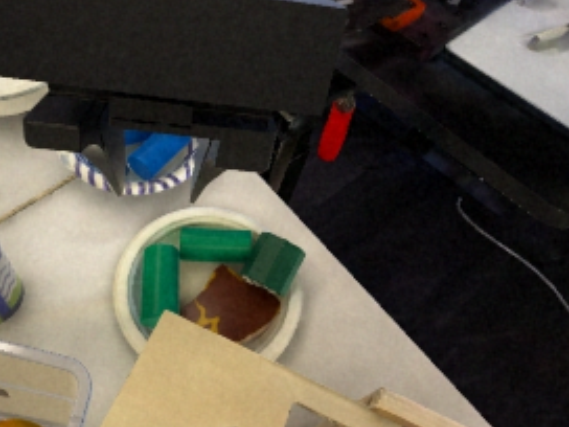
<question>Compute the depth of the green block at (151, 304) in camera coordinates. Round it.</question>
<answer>34 cm</answer>
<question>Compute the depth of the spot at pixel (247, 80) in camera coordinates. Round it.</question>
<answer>11 cm</answer>
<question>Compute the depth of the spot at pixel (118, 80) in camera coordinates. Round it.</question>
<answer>11 cm</answer>
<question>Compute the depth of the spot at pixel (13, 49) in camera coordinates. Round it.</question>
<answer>10 cm</answer>
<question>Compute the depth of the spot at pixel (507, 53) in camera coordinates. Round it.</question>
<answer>40 cm</answer>
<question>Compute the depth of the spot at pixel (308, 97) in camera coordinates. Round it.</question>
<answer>12 cm</answer>
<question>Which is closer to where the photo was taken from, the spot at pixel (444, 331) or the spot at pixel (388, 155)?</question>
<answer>the spot at pixel (444, 331)</answer>
